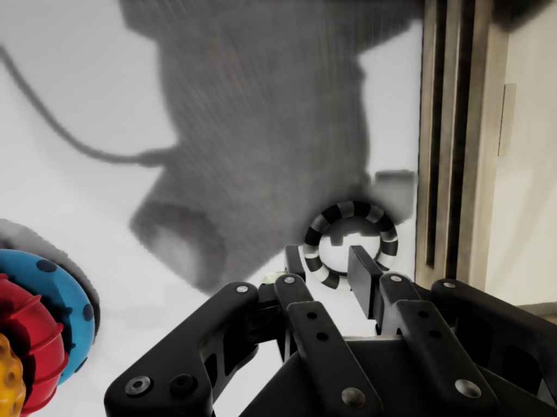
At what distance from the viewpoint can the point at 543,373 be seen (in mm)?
84

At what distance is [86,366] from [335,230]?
19.5 cm

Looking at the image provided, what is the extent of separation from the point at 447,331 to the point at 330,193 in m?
0.117

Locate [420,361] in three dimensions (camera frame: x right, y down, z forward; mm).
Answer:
(35, 38, 77)

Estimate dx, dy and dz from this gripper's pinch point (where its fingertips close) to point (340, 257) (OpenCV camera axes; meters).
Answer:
(0.017, 0.004, 0.036)

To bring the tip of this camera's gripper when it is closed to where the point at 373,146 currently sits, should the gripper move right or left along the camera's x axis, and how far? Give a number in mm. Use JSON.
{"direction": "right", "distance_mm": 33}

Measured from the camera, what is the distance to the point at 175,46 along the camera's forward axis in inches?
6.57

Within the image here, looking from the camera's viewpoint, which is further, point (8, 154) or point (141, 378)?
point (8, 154)

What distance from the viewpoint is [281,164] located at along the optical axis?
0.186m

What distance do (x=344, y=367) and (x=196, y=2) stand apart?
0.182 metres

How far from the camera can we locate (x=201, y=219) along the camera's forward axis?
19.1cm

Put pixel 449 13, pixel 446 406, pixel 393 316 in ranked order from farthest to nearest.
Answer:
1. pixel 449 13
2. pixel 393 316
3. pixel 446 406

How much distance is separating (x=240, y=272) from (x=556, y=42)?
0.231 m

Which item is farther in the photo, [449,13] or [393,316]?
[449,13]

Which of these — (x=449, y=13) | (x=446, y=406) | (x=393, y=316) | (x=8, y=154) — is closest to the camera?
(x=446, y=406)

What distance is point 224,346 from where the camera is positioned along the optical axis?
0.384ft

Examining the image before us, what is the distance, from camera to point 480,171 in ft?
0.453

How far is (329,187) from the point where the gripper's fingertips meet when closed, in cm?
4.8

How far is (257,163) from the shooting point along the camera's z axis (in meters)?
0.185

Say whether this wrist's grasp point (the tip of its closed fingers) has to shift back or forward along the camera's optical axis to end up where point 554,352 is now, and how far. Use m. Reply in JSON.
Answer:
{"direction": "back", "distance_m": 0.085}

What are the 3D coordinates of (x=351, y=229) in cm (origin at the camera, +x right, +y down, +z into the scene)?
(4.7, 1.4, 19.9)

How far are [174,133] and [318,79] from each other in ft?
0.291

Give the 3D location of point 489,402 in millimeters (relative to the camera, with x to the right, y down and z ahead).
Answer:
(43, 39, 62)

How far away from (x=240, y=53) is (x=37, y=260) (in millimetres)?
165

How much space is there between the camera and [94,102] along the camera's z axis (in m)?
0.171

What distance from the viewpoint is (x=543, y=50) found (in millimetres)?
176

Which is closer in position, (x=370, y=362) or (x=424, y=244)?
(x=370, y=362)
